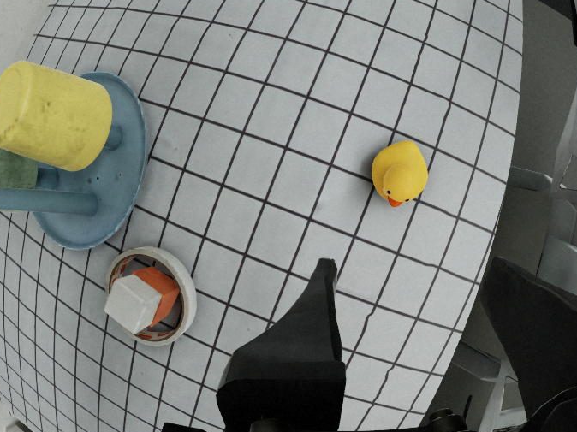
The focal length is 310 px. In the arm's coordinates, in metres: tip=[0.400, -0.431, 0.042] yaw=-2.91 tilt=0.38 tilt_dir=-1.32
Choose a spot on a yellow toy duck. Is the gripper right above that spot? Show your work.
Yellow toy duck: at (395, 172)
Spot straight below the gripper: (369, 241)
Offset right in the picture: about 0.010 m
Offset up in the picture: about 0.052 m
Picture right, in the arm's axes = (cos(yaw), sin(yaw)) = (cos(-2.91), sin(-2.91)) = (-0.973, -0.230)
Picture up, in the arm's axes = (-sin(yaw), cos(yaw)) = (0.230, -0.973)
Move = offset right * picture right + offset up * picture up = 0.010 * (-0.973, -0.230) + 0.052 * (0.230, -0.973) = (0.002, -0.053) m
Goal = tip + move = (0.400, -0.431) + (0.002, -0.053) = (0.402, -0.484) m
Length of the move = sqrt(0.002^2 + (-0.053)^2) = 0.053 m
Lined up (within 0.02 m)? 0.053 >= 0.02, so no
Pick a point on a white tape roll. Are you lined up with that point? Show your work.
White tape roll: at (121, 259)
Spot straight below the gripper: (369, 241)
Offset right in the picture: about -0.213 m
Offset up in the picture: about -0.023 m
Picture right, in the arm's axes = (cos(yaw), sin(yaw)) = (cos(-2.91), sin(-2.91)) = (-0.973, -0.230)
Picture up, in the arm's axes = (-sin(yaw), cos(yaw)) = (0.230, -0.973)
Move = offset right * picture right + offset up * picture up = -0.213 * (-0.973, -0.230) + (-0.023) * (0.230, -0.973) = (0.202, 0.071) m
Goal = tip + move = (0.400, -0.431) + (0.202, 0.071) = (0.602, -0.360) m
Length of the move = sqrt(0.202^2 + 0.071^2) = 0.214 m
Lined up (within 0.02 m)? 0.214 >= 0.02, so no
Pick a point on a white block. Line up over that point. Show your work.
White block: at (137, 306)
Spot straight below the gripper: (369, 241)
Offset right in the picture: about -0.170 m
Offset up in the picture: about -0.047 m
Picture right, in the arm's axes = (cos(yaw), sin(yaw)) = (cos(-2.91), sin(-2.91)) = (-0.973, -0.230)
Picture up, in the arm's axes = (-sin(yaw), cos(yaw)) = (0.230, -0.973)
Move = offset right * picture right + offset up * picture up = -0.170 * (-0.973, -0.230) + (-0.047) * (0.230, -0.973) = (0.155, 0.085) m
Goal = tip + move = (0.400, -0.431) + (0.155, 0.085) = (0.555, -0.346) m
Length of the move = sqrt(0.155^2 + 0.085^2) = 0.177 m
Lined up before moving (within 0.02 m)? 0.177 >= 0.02, so no
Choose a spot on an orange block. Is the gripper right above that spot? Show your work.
Orange block: at (161, 284)
Spot straight below the gripper: (369, 241)
Offset right in the picture: about -0.170 m
Offset up in the picture: about -0.039 m
Picture right, in the arm's axes = (cos(yaw), sin(yaw)) = (cos(-2.91), sin(-2.91)) = (-0.973, -0.230)
Picture up, in the arm's axes = (-sin(yaw), cos(yaw)) = (0.230, -0.973)
Move = offset right * picture right + offset up * picture up = -0.170 * (-0.973, -0.230) + (-0.039) * (0.230, -0.973) = (0.156, 0.077) m
Goal = tip + move = (0.400, -0.431) + (0.156, 0.077) = (0.556, -0.354) m
Length of the move = sqrt(0.156^2 + 0.077^2) = 0.174 m
Lined up (within 0.02 m)? 0.174 >= 0.02, so no
